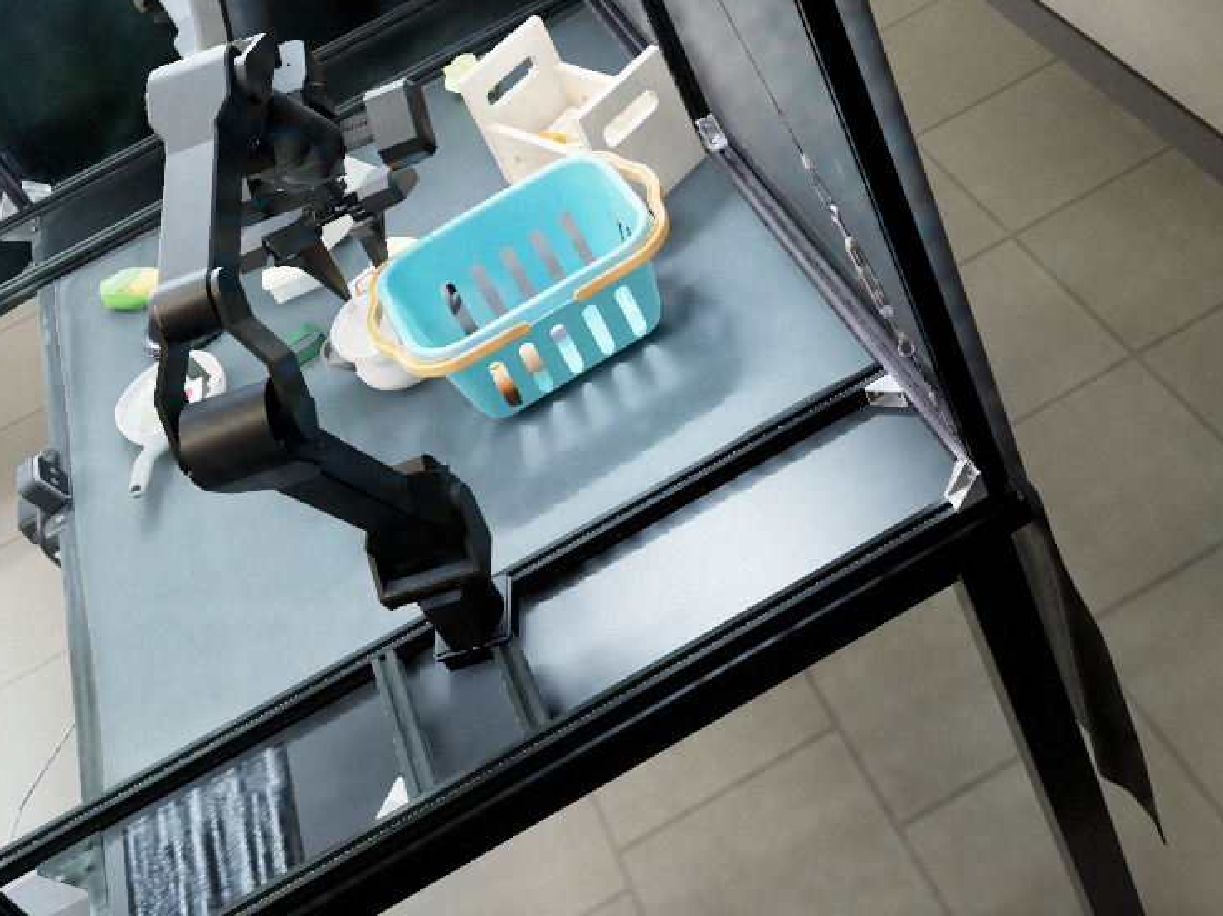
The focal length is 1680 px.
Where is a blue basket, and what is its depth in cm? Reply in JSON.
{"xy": [604, 316], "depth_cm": 149.9}
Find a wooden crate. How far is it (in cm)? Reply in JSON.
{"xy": [644, 120], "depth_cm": 165.8}
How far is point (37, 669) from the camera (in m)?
2.679
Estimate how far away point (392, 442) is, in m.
1.568
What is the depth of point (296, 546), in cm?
150.6
